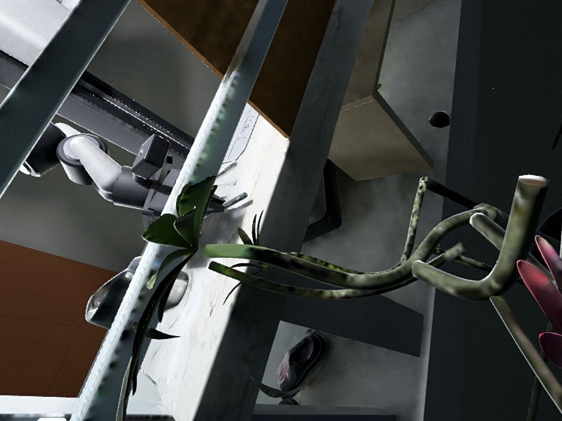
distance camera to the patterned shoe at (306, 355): 946 mm
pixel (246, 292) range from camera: 413 mm
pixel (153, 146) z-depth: 385 mm
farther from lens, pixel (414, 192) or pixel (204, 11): pixel (414, 192)
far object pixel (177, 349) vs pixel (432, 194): pixel (432, 194)
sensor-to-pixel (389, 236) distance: 929 mm
